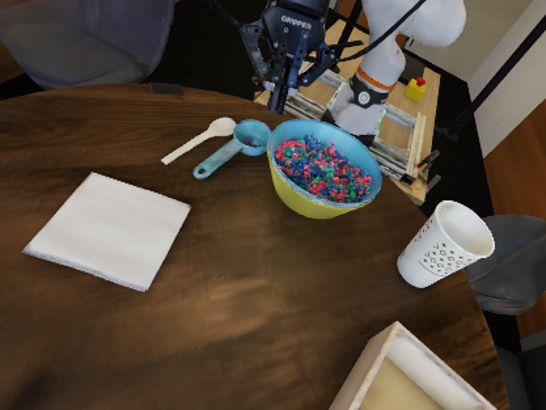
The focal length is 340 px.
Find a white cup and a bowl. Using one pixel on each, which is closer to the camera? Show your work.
White cup: pixel (445, 241), depth ≈ 41.4 cm
Bowl: pixel (324, 134), depth ≈ 54.8 cm
Comparison: 41.4 < 54.8
Answer: white cup
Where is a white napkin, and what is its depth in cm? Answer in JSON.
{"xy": [81, 233], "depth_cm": 36.2}
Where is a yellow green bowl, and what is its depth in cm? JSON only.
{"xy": [307, 210], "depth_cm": 46.6}
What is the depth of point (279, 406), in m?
0.333
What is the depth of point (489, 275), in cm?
135.7
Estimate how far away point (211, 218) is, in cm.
44.0
